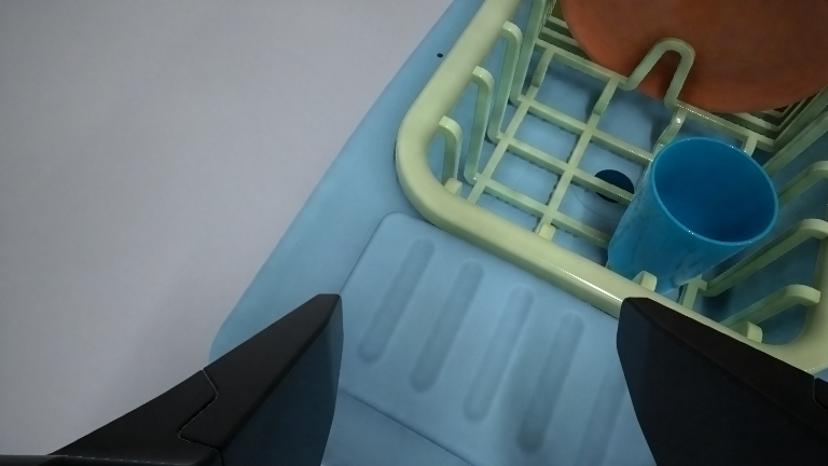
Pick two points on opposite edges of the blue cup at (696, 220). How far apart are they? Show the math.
True size: about 3.7 cm
Edges: (637, 189), (746, 247)
Size in the image = sqrt((746 - 637)^2 + (247 - 189)^2) = 123 px
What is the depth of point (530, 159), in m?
0.261
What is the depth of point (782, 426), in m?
0.065
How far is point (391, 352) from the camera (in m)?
0.156
